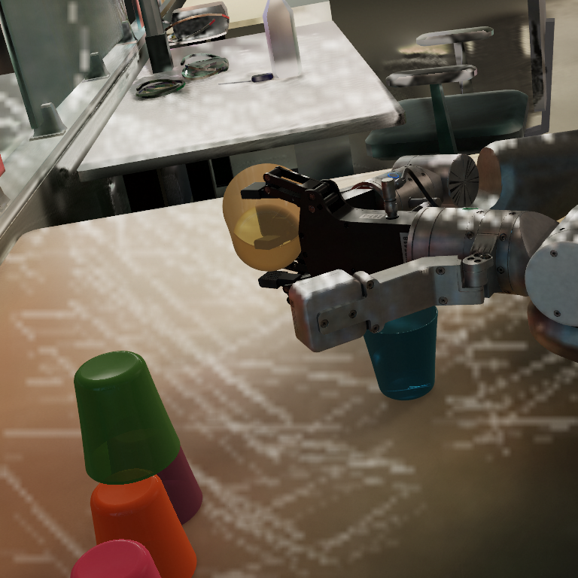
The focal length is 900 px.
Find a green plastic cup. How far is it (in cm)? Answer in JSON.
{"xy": [121, 418], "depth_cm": 69.4}
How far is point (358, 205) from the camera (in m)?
0.86
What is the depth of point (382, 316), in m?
0.58
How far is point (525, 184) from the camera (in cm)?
95.1
